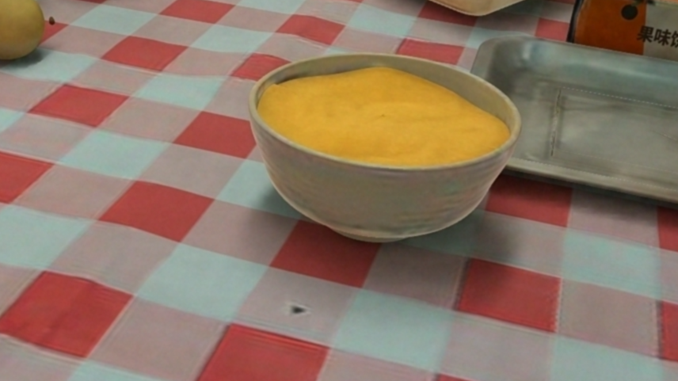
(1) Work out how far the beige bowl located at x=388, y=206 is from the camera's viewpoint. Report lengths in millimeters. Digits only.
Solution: 376
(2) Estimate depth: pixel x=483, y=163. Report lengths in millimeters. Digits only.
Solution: 375
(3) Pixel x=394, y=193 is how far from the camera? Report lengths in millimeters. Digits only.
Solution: 370
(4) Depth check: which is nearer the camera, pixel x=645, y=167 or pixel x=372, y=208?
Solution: pixel x=372, y=208
